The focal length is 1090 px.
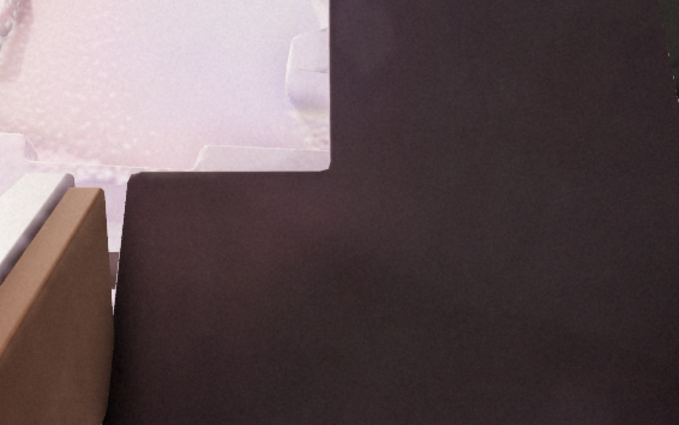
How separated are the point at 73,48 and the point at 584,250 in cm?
15.3

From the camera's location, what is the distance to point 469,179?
11.3cm

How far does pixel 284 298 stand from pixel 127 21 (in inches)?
5.78

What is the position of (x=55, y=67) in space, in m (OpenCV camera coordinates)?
(-0.060, -0.031, 0.230)

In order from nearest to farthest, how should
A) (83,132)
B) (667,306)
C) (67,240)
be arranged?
1. (67,240)
2. (667,306)
3. (83,132)

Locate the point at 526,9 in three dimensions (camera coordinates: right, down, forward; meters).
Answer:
(0.021, -0.023, 0.125)

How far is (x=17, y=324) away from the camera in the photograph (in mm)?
71

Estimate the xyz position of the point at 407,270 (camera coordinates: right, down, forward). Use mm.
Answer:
(7, 6, 108)

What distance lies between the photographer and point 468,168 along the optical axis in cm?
11.4

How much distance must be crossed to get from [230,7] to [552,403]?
0.523 feet

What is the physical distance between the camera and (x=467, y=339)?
0.104 meters

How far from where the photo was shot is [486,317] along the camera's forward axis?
105 millimetres

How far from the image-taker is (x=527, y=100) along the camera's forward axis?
0.118 m

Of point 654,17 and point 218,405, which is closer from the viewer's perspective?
point 218,405

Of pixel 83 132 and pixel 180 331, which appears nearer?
pixel 180 331

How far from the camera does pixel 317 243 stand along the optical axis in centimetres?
10.9

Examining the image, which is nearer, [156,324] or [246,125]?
[156,324]

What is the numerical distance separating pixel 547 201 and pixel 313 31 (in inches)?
4.85

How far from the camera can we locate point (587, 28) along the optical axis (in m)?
0.124

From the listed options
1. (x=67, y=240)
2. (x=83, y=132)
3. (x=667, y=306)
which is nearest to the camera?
(x=67, y=240)

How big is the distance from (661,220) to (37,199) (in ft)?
0.201

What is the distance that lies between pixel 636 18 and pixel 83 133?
130 mm

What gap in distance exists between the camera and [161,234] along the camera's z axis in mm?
109
